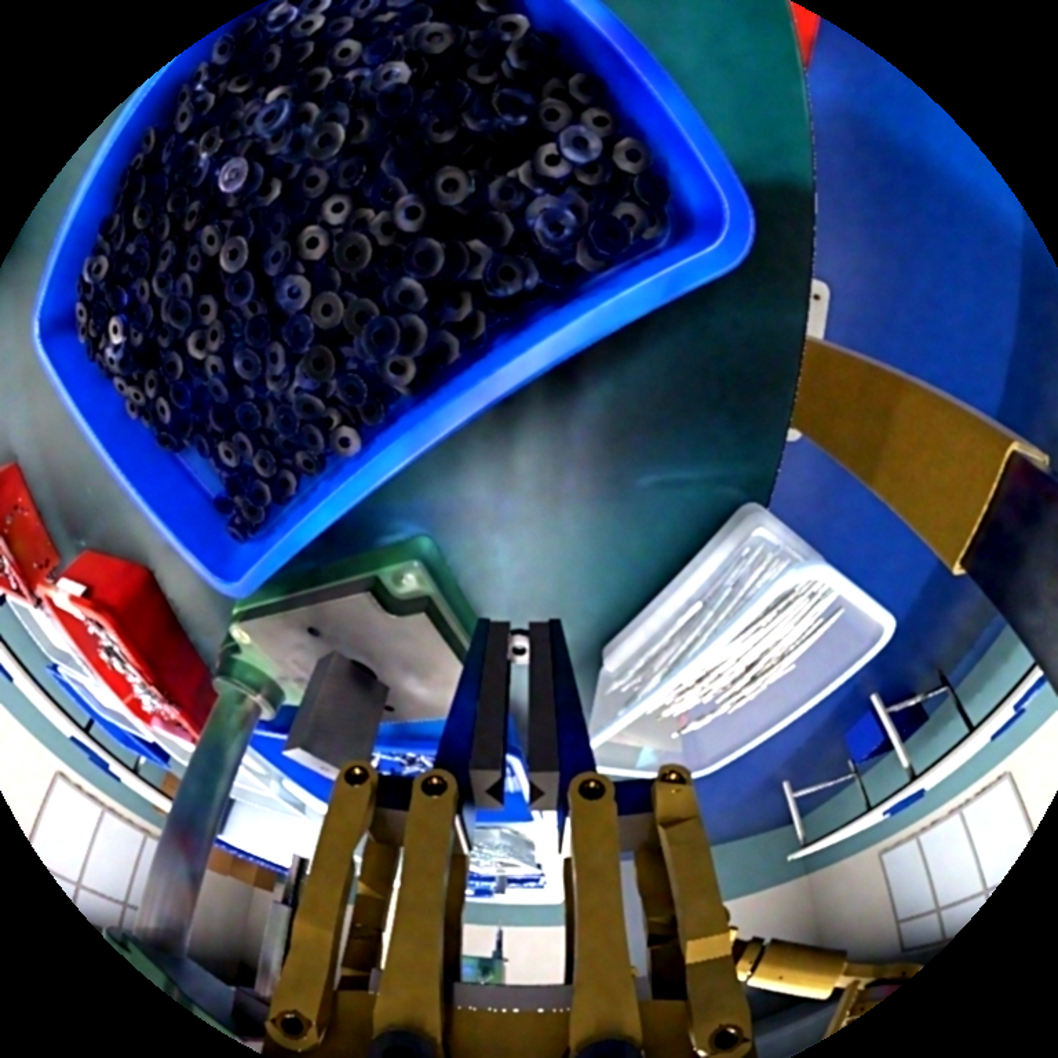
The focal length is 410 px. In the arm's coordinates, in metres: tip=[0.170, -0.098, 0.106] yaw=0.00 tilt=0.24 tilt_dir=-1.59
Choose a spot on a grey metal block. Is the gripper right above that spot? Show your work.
Grey metal block: pixel (342, 703)
Spot straight below the gripper: (522, 534)
Gap right in the picture ≈ -0.101 m
Gap up in the picture ≈ -0.072 m
Picture right, in the arm's axes = (cos(yaw), sin(yaw)) = (cos(0.00), sin(0.00)) = (1.000, 0.000)
Picture up, in the arm's axes = (-sin(yaw), cos(yaw)) = (0.000, 1.000)
Move = gap right × picture right + gap up × picture up = -0.101 × (1.000, 0.000) + (-0.072) × (0.000, 1.000) = (-0.101, -0.072) m
New position = tip + move = (0.170, -0.098) + (-0.101, -0.072) = (0.069, -0.170) m
Length of the move = √((-0.101)² + (-0.072)²) = 0.124 m
Lined up (within 0.02 m)? 0.124 ≥ 0.02, so no
